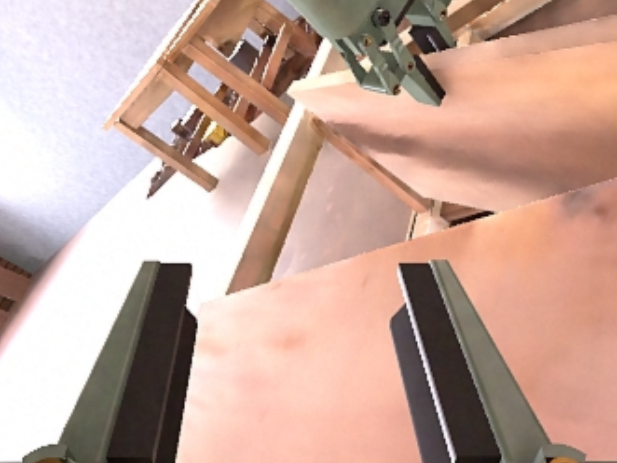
With the gripper as reference, pixel x=321, y=4 sits to the right.
The axial distance from the jaws to pixel x=321, y=4 is 9 inches.
In this camera frame, the fingers aim at pixel x=321, y=4 once they move up.
